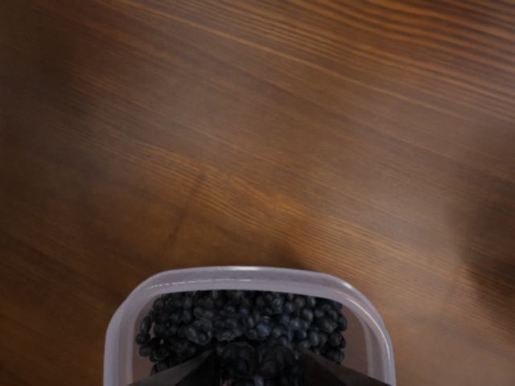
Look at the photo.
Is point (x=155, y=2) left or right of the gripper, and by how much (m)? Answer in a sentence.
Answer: The side-to-side move that centers the gripper on point (x=155, y=2) is 0.101 m left.
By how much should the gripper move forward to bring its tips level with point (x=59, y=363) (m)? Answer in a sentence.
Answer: Along the tool axis, point (x=59, y=363) sits beyond the tool tip by 0.094 m.
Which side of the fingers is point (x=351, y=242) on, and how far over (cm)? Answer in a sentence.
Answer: Lining my fingers up with point (x=351, y=242) takes a sideways move of 8.1 cm right.
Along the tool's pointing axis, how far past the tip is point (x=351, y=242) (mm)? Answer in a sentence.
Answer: Ignoring sideways offset, point (x=351, y=242) is ahead of the fingertips along the tool axis by 60 mm.
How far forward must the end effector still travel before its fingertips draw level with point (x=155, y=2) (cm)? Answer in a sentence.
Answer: Looking down the gripper's axis, the fingertips are behind point (x=155, y=2) by 5.0 cm.
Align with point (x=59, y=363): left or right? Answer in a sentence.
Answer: With the gripper as reference, point (x=59, y=363) sits to the left.
